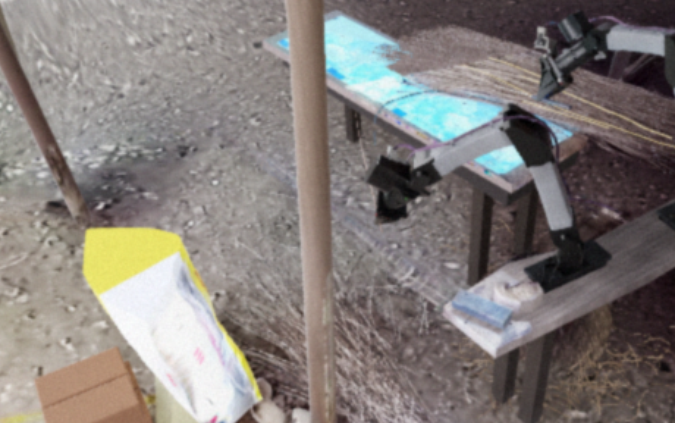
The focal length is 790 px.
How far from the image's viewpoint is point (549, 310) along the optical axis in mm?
1841

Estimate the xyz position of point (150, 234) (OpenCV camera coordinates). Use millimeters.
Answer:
(-457, 56, 1935)

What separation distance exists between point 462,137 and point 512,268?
16.38 inches

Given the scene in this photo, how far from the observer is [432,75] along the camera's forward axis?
2531 mm

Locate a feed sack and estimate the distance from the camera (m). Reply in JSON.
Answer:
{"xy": [125, 281], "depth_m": 1.908}

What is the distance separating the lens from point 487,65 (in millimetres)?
2508

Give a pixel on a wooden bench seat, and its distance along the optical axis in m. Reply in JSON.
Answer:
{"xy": [640, 246], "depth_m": 1.986}

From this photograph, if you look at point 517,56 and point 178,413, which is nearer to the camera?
point 178,413

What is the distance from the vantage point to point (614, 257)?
77.17 inches

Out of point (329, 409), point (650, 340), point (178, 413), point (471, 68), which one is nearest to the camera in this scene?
point (329, 409)

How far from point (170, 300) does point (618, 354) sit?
4.249ft

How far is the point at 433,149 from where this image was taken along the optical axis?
5.784 ft

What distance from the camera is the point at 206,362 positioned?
1.962 meters

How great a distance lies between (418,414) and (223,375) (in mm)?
552

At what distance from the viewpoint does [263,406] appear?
7.239 ft

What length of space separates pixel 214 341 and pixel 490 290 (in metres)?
0.701

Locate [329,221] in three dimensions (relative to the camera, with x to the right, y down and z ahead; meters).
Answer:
(-0.017, 0.020, 1.672)

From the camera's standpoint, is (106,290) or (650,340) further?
(650,340)

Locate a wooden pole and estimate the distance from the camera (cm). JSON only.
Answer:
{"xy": [313, 132], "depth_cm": 152.3}

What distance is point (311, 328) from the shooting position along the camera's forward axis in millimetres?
1840
